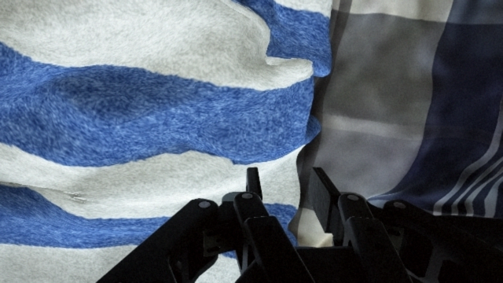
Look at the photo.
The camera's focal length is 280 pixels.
(1) The gripper should point straight at the spot at 3,165. How far must it move in each in-plane direction? Report lengths in centimeters. Use signs: + is right and up.
Solution: -17.6, 0.7
(2) Distance from the jaw tips to the spot at 155,85 along the approach axis? Report lengths in centimeters.
Solution: 1.3
(3) Report the distance the spot at 13,226 lies ahead of the fingertips along the gripper's heading. Report lengths in centimeters.
Solution: 1.4
(4) Determine if the end effector, advanced 3.7 centimetres along its pointing direction, would still be short of the spot at 3,165.
Solution: No.
